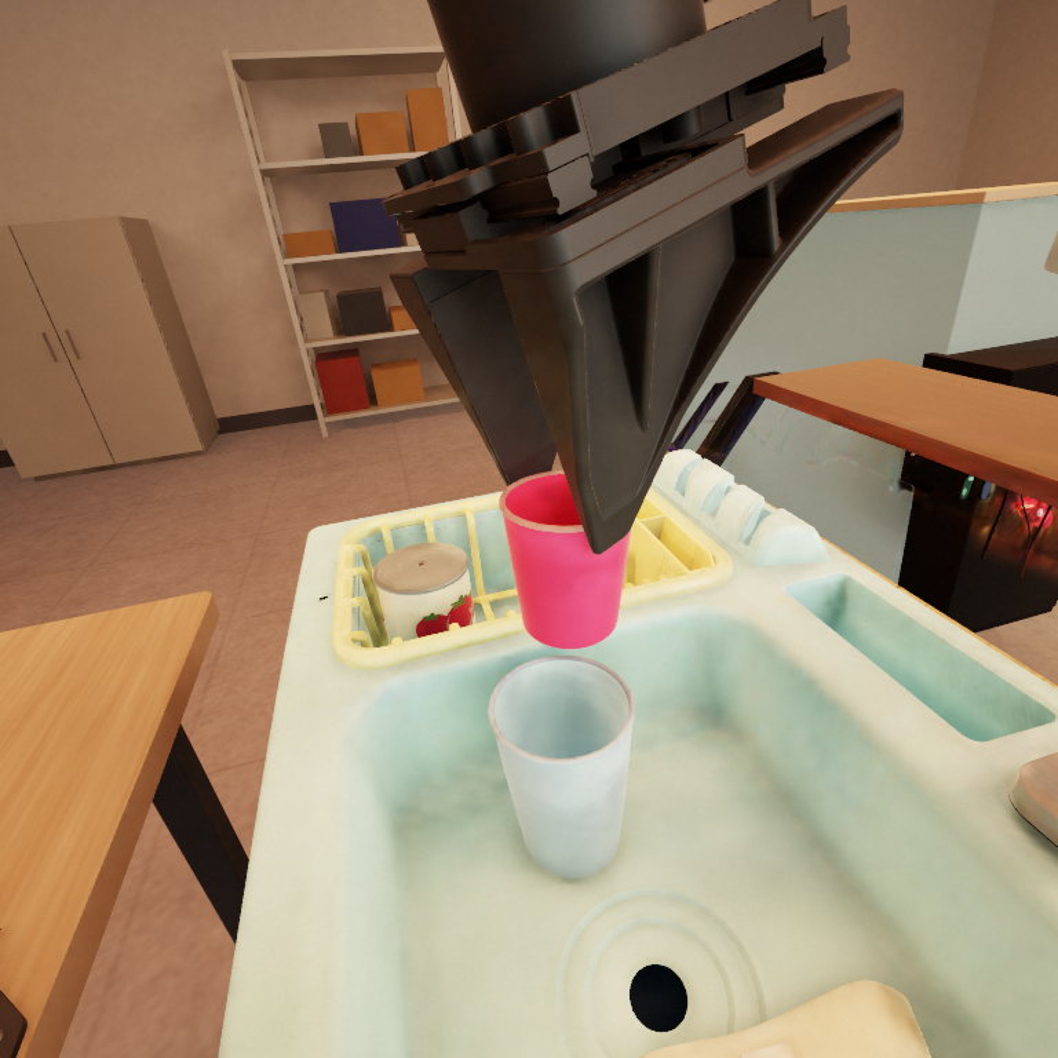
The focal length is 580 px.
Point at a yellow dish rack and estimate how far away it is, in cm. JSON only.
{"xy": [360, 656], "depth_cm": 23.4}
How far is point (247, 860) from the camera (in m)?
0.625
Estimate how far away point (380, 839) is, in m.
0.207
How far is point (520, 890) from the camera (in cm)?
20.9
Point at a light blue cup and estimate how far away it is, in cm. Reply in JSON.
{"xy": [547, 734], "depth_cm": 22.9}
